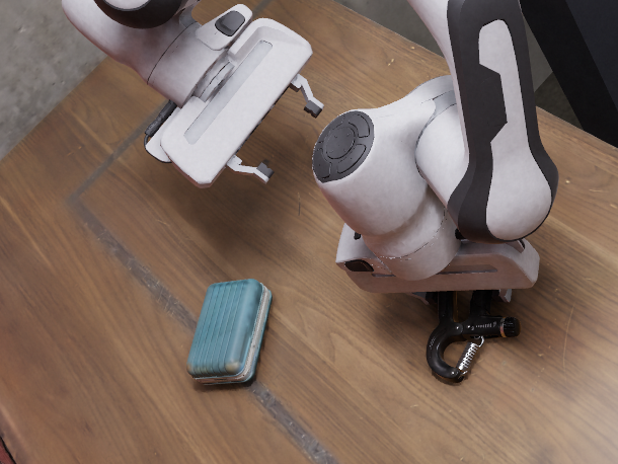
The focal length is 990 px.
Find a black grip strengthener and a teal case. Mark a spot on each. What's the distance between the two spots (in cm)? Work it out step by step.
Black grip strengthener: pixel (478, 318), depth ~ 104.2 cm
Teal case: pixel (241, 311), depth ~ 115.0 cm
Offset in the image plane ~ 27.1 cm
Depth offset = 115.0 - 104.2 = 10.8 cm
Total distance = sqrt(offset in the image plane**2 + depth offset**2) = sqrt(27.1**2 + 10.8**2) = 29.2 cm
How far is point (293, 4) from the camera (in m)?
1.545
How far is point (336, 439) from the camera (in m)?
1.053
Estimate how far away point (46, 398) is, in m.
1.269
